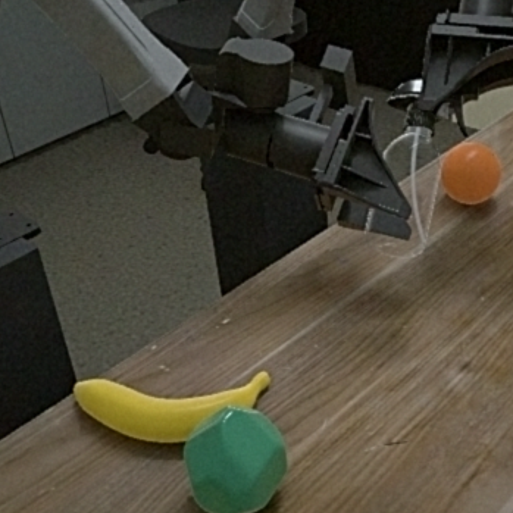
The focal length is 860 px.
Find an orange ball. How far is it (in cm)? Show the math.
Position in the image: (466, 175)
Edges: (470, 142), (470, 204)
Apparent size = 204 - 142 = 62 px
Actual size: about 7.4 cm
Depth = focal length * actual size / apparent size = 860 * 7.4 / 62 = 102.6 cm
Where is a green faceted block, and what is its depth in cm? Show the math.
Position in the image: (232, 447)
Edges: (221, 408), (251, 512)
Apparent size = sqrt((251 - 221)^2 + (512 - 408)^2) = 108 px
Actual size: about 8.0 cm
Depth = focal length * actual size / apparent size = 860 * 8.0 / 108 = 63.7 cm
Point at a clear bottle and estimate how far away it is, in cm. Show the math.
Position in the image: (390, 231)
Edges: (390, 255), (421, 126)
Apparent size = sqrt((421 - 390)^2 + (255 - 126)^2) = 133 px
Actual size: about 13.3 cm
Depth = focal length * actual size / apparent size = 860 * 13.3 / 133 = 86.0 cm
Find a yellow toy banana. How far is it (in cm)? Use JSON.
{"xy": [134, 410], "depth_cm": 73.4}
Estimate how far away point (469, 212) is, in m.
1.045
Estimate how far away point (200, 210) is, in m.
2.719
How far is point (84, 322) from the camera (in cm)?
227.0
